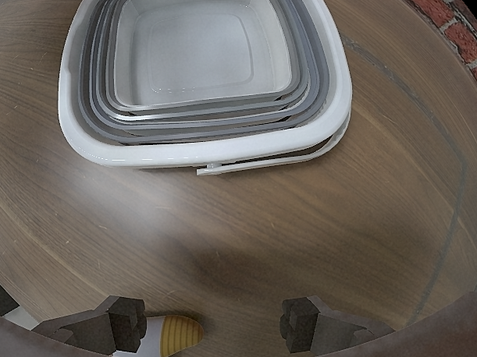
Prompt: How far is the open bucket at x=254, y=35 beyond where the jaws currently end, along the gripper axis in cm? Use a full sentence.
Response: The along-axis distance from the fingertips to the open bucket works out to 9.2 centimetres.

Prompt: Give the horizontal offset in the image from the fingertips to the open bucket. Answer in cm. Use a full sentence.
Response: The side-to-side move that centers the gripper on the open bucket is 4.1 centimetres right.

Prompt: how to center the jaws on pixel x=384, y=166? left or right, up or down, how much
Answer in cm. Use a full sentence.
Response: The alignment correction needed for pixel x=384, y=166 in the tool frame is 17.8 centimetres right and 8.2 centimetres up.

Prompt: how far left or right do the fingers have to go to be in line with pixel x=147, y=80
Answer in cm. Use a full sentence.
Response: The lateral offset of pixel x=147, y=80 from the gripper fingertips is 5.9 centimetres left.

